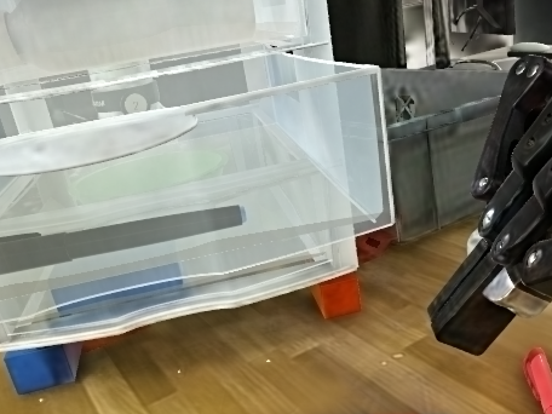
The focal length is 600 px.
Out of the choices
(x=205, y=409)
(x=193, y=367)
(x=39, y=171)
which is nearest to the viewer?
(x=39, y=171)

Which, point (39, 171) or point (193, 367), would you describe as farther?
point (193, 367)

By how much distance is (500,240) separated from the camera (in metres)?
0.197

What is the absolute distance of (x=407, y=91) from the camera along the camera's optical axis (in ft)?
3.072

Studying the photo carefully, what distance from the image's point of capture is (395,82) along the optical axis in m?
0.956

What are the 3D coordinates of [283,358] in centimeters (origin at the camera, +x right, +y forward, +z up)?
(0.6, 44.2, -11.4)

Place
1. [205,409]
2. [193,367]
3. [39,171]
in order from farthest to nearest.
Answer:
1. [193,367]
2. [205,409]
3. [39,171]

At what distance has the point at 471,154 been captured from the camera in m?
0.623

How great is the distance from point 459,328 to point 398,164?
0.379 meters

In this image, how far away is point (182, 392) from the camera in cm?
42.3

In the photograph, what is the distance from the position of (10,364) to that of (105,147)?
304mm

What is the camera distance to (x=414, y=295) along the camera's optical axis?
1.641 feet

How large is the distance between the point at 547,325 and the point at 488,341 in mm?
244

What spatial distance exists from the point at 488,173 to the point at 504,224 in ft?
0.086

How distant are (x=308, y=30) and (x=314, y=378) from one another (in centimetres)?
23.2

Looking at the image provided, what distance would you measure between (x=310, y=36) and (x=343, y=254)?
15.3 centimetres

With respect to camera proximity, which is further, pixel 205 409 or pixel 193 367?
pixel 193 367

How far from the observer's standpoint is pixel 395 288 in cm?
51.8

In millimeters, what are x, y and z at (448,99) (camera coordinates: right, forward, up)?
(247, 864, 151)

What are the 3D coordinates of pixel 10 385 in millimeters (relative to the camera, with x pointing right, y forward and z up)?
(-209, 473, -141)

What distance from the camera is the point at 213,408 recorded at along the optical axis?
15.69 inches

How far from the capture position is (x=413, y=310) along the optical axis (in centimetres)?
47.7
